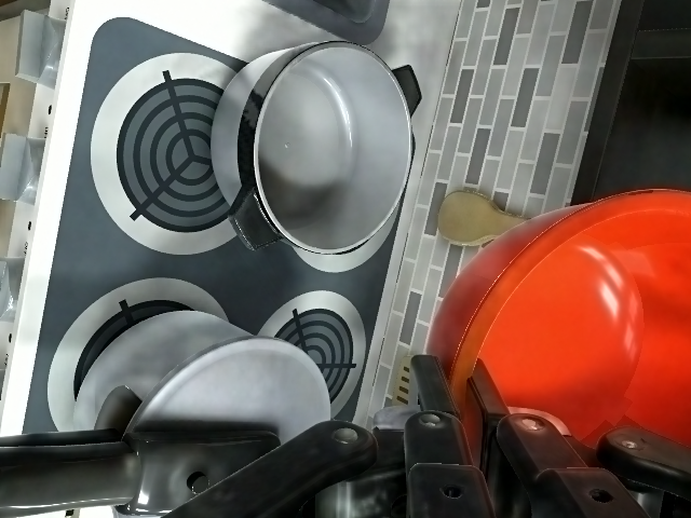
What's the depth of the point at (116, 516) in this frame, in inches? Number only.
11.1
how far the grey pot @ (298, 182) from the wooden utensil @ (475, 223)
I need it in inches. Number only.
5.3
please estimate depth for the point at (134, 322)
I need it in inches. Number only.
14.2
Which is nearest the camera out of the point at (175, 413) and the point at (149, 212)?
point at (175, 413)
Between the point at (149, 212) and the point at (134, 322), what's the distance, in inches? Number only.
2.6
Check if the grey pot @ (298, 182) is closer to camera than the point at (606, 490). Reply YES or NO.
NO
